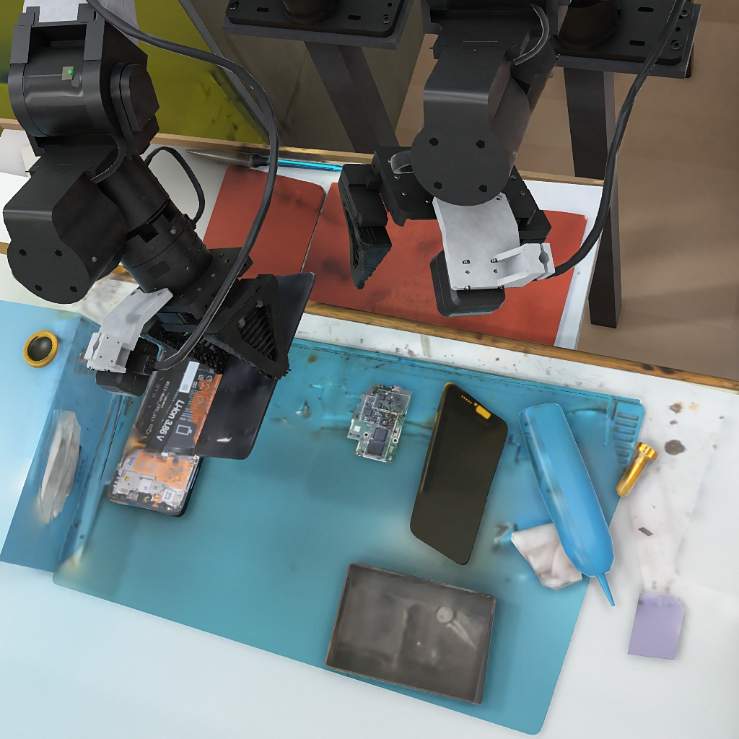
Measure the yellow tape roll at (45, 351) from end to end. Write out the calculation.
Real size ≈ 3.3 cm
Endpoints: (27, 362), (54, 335)
Size in the image = sqrt((54 - 27)^2 + (362 - 335)^2) = 38 px
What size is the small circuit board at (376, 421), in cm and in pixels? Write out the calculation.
Real size ≈ 6.4 cm
Endpoints: (366, 457), (387, 387)
Size in the image = sqrt((387 - 366)^2 + (457 - 387)^2) = 73 px
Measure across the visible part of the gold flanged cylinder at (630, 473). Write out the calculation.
Real size ≈ 4.5 cm
Endpoints: (617, 493), (649, 446)
Size in the image = sqrt((649 - 617)^2 + (493 - 446)^2) = 57 px
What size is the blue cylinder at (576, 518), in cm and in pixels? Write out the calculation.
Real size ≈ 15.3 cm
Endpoints: (535, 405), (604, 593)
Size in the image = sqrt((604 - 535)^2 + (593 - 405)^2) = 200 px
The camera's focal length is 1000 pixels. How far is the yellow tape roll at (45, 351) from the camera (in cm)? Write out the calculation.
Distance = focal length * real size / size in the image = 1000 * 3.3 / 38 = 86.8 cm
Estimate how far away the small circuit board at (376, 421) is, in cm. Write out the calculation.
Distance = focal length * real size / size in the image = 1000 * 6.4 / 73 = 87.7 cm
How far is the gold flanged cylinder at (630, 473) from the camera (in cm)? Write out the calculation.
Distance = focal length * real size / size in the image = 1000 * 4.5 / 57 = 78.9 cm
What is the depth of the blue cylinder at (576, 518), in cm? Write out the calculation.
Distance = focal length * real size / size in the image = 1000 * 15.3 / 200 = 76.5 cm
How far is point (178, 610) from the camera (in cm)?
84.5
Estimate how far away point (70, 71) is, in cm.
62.8
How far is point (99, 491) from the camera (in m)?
0.903
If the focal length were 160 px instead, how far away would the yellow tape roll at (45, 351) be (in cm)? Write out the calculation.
Distance = focal length * real size / size in the image = 160 * 3.3 / 38 = 13.9 cm
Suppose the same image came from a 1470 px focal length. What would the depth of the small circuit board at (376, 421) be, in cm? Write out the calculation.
Distance = focal length * real size / size in the image = 1470 * 6.4 / 73 = 128.9 cm
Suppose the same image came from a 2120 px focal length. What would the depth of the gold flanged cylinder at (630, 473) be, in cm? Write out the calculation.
Distance = focal length * real size / size in the image = 2120 * 4.5 / 57 = 167.4 cm
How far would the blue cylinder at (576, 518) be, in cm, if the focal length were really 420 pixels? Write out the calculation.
Distance = focal length * real size / size in the image = 420 * 15.3 / 200 = 32.1 cm
